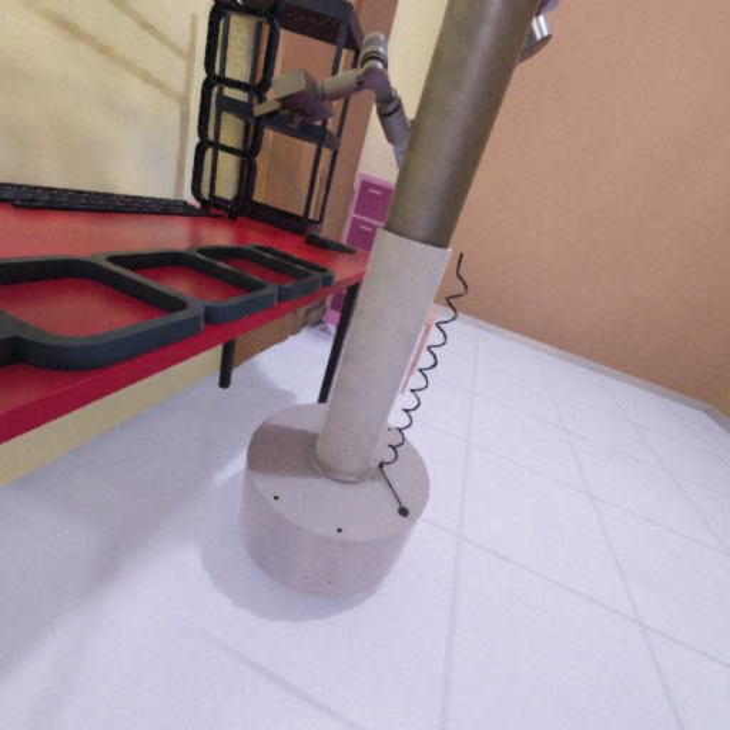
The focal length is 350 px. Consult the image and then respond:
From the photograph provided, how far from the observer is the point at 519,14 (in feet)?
1.69

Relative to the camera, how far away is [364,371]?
30.15 inches

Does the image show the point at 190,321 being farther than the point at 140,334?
Yes

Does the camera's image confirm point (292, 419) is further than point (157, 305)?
Yes

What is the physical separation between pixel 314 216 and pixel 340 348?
980 mm

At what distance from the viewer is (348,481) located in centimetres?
88.5

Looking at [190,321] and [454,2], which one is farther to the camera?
[454,2]

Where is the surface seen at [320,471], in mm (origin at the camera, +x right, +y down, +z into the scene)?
(-115, 272, 894)

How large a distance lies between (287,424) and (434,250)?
650 millimetres

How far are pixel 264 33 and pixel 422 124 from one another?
37.54 inches

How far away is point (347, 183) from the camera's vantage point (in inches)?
85.62

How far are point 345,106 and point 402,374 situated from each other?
3.107 ft

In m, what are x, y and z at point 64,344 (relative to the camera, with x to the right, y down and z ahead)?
(-0.231, -0.016, 0.268)

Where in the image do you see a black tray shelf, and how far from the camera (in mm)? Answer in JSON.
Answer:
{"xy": [281, 223], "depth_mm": 1143}

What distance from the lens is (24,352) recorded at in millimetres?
266

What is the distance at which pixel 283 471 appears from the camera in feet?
2.85

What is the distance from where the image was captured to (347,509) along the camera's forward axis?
0.82 meters

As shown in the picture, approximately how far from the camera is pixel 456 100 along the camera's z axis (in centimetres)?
55.4
